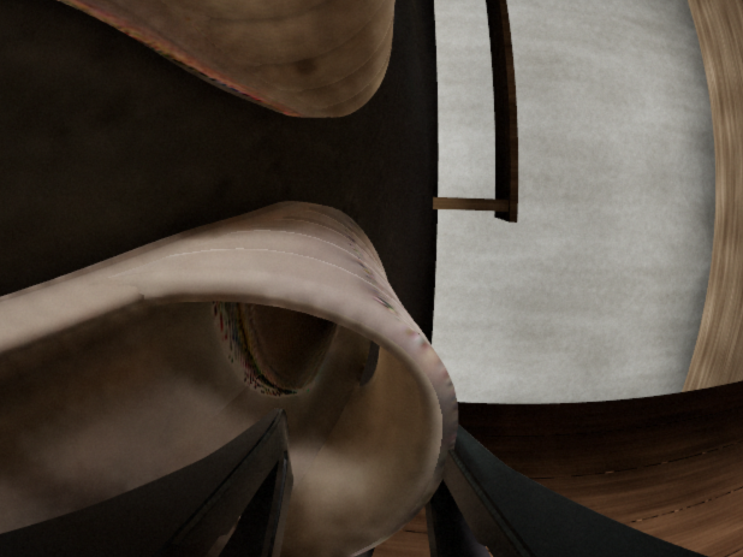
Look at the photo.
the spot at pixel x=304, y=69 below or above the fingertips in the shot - above
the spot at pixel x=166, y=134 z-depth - 9.1 cm
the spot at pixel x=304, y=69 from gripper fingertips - 10.8 cm
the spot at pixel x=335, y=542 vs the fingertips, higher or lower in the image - lower
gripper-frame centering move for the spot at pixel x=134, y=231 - 6.3 cm left, 5.5 cm up
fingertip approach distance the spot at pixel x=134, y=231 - 1.0 cm
